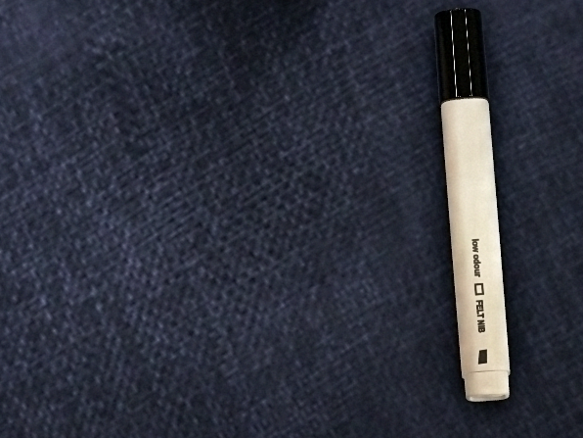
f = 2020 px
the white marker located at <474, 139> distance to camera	28.3 inches
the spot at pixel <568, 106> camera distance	28.9 inches
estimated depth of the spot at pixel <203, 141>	29.5 inches
